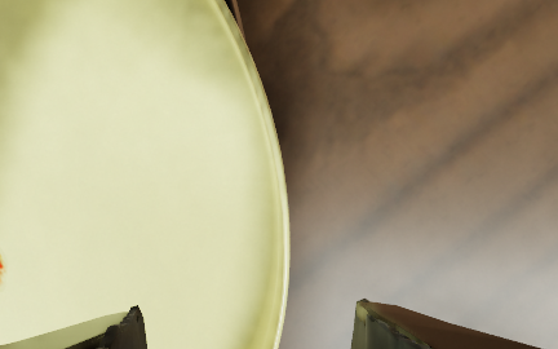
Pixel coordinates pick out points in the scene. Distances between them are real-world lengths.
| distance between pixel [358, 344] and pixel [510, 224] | 9.6 cm |
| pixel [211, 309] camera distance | 15.3 cm |
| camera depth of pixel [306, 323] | 17.8 cm |
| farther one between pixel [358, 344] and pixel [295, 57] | pixel [295, 57] |
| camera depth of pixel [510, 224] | 16.1 cm |
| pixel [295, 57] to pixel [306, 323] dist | 7.5 cm |
